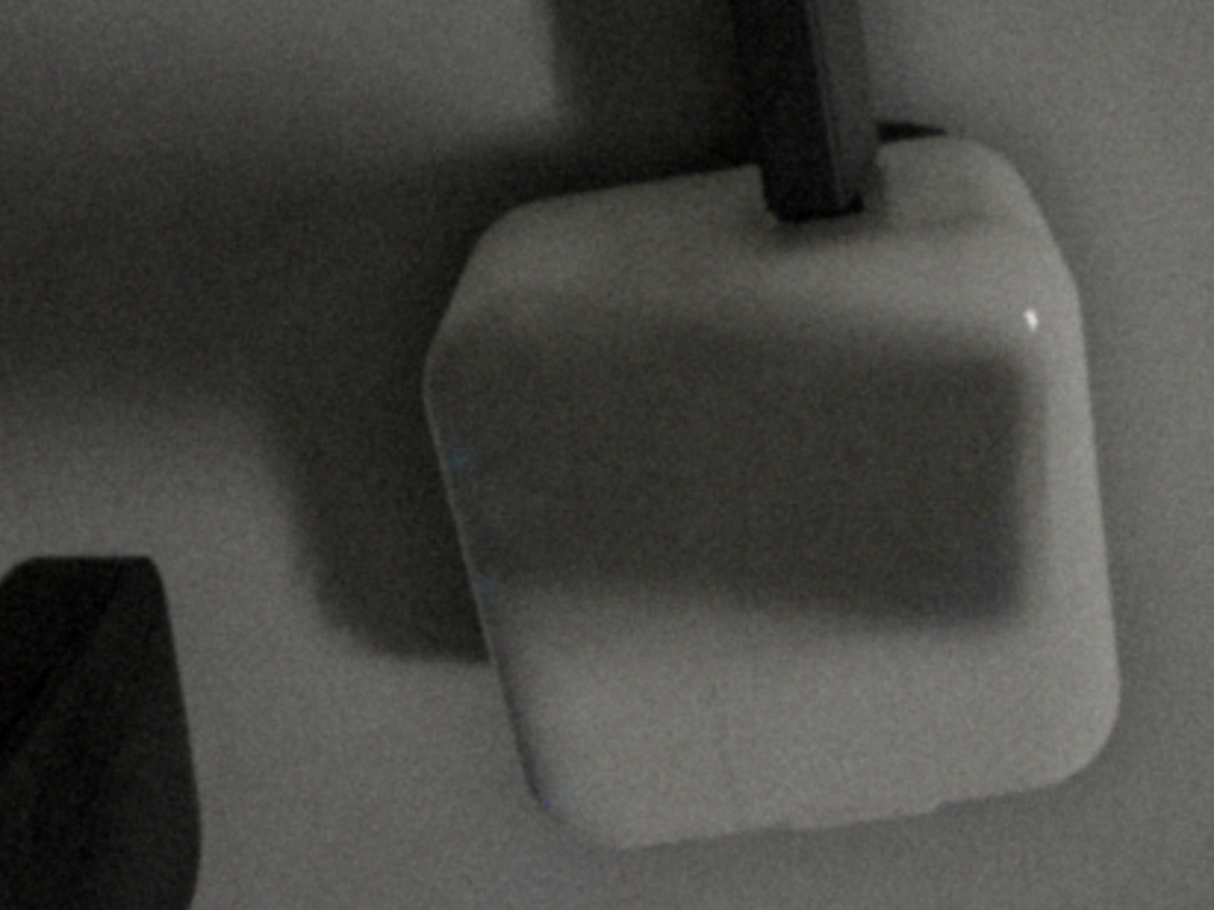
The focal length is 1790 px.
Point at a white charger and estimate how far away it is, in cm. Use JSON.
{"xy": [611, 390], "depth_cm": 11.7}
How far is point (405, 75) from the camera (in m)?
0.137
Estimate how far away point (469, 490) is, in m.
0.121
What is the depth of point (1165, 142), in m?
0.140
